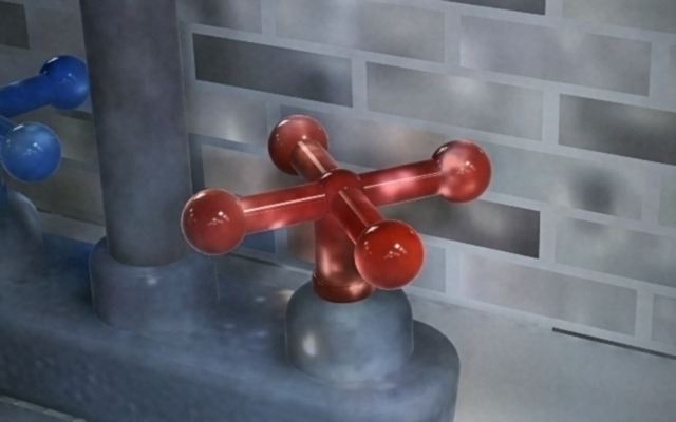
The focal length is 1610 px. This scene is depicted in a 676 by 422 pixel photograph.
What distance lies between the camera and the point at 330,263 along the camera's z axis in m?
0.303

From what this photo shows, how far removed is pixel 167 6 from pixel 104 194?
42 mm

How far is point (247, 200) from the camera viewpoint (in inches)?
11.57

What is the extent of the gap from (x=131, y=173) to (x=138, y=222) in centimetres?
1.1

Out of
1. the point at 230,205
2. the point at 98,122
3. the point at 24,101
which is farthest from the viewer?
the point at 24,101

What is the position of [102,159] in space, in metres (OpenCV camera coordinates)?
(-0.046, -0.010, 0.315)

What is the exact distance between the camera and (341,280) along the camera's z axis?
0.996ft

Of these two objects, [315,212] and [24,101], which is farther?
[24,101]

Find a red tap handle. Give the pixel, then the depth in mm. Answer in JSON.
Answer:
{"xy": [211, 223], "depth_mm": 288}

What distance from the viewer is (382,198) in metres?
0.301

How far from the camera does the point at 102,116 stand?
1.013 ft

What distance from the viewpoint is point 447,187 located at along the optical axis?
30.4 cm

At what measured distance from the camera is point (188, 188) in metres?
0.321

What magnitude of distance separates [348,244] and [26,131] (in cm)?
7.0

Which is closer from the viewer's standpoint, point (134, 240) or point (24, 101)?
point (134, 240)

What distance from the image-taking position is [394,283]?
0.909 feet

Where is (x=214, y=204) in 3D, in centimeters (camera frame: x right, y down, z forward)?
(-2.2, -0.1, 28.9)

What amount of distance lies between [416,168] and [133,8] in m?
0.060
